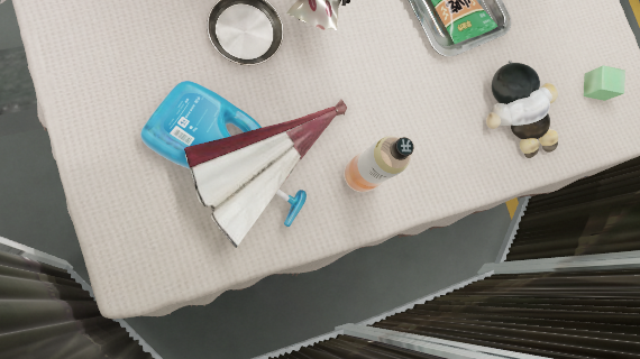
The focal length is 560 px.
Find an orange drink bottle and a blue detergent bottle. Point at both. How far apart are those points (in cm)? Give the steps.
Orange drink bottle: pixel (369, 163), depth ≈ 89.0 cm
Blue detergent bottle: pixel (204, 123), depth ≈ 92.2 cm
Gap in the image plane ≈ 27.5 cm
Depth gap = 92.2 - 89.0 = 3.2 cm
Straight-line distance = √(gap in the image plane² + depth gap²) = √(27.5² + 3.2²) = 27.7 cm
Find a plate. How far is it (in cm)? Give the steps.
Pixel: (240, 40)
Edge pixels: (206, 28), (282, 28)
Size in the image = 282 - 206 = 76 px
Real size ≈ 14.0 cm
Depth = focal length · real size / size in the image = 560 · 14.0 / 76 = 103.2 cm
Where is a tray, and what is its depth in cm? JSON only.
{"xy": [431, 18], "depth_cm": 112.2}
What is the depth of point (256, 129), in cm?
94.3
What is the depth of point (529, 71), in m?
1.05
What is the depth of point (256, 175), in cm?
93.3
